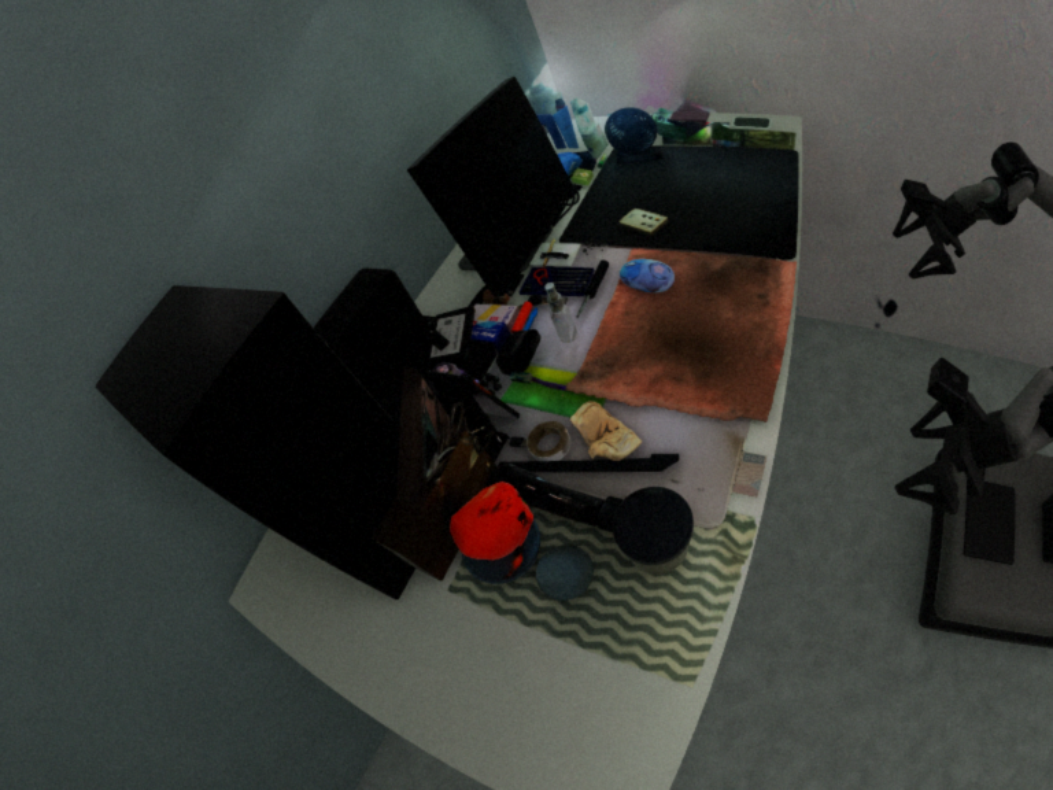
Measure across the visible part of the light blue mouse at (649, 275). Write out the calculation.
Real size ≈ 8.9 cm
Edge pixels: (619, 275), (674, 275)
Apparent size = 674 - 619 = 55 px
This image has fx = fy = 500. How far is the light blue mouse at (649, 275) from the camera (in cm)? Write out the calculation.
Distance from the camera = focal length * real size / apparent size = 500 * 8.9 / 55 = 80.9 cm
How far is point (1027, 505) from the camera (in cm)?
75.9
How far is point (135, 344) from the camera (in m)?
0.482
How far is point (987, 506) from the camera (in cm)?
80.6
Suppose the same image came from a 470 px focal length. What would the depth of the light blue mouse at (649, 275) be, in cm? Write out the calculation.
Distance from the camera = focal length * real size / apparent size = 470 * 8.9 / 55 = 76.1 cm
